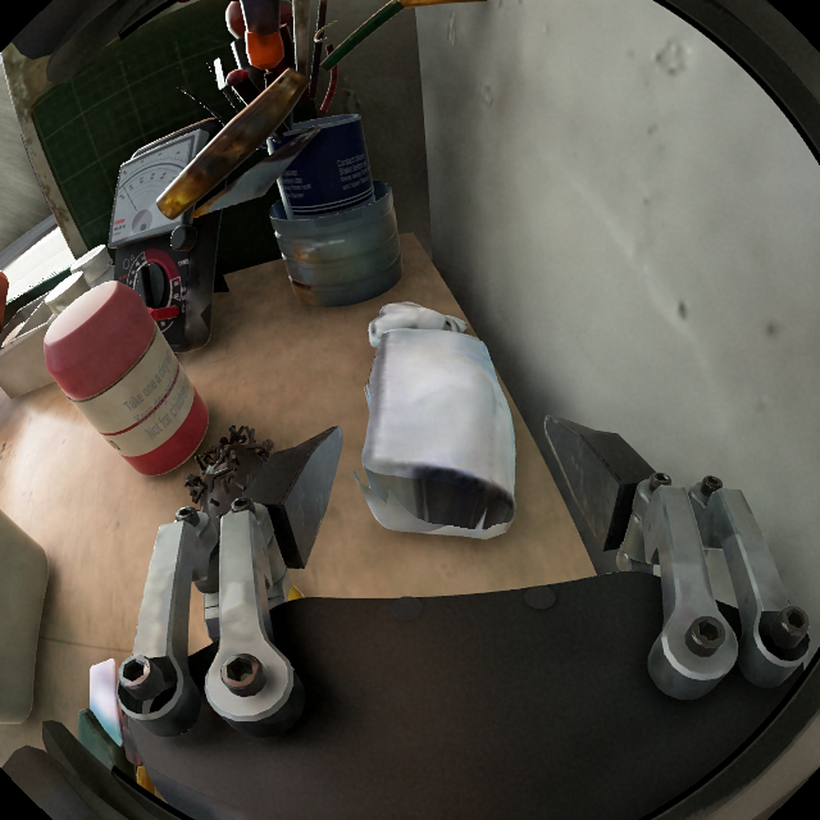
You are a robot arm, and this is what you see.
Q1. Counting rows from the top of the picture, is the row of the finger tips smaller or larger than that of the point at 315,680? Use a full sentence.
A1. The row number is smaller for the finger tips.

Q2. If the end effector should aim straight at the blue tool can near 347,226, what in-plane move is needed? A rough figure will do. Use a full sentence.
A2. The planar move that aligns the end effector with the blue tool can near 347,226 is 2 inches to the left and 3 inches up.

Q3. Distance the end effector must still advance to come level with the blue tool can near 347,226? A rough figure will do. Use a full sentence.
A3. Ignoring sideways offset, the blue tool can near 347,226 is ahead of the fingertips along the gripper's pointing direction by 5 inches.

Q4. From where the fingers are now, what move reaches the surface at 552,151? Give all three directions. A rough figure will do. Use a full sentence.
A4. Reaching the surface at 552,151 means the fingers travel 2 inches to the right, 5 inches up and 1 inch forward.

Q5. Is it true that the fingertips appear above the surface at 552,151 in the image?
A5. No.

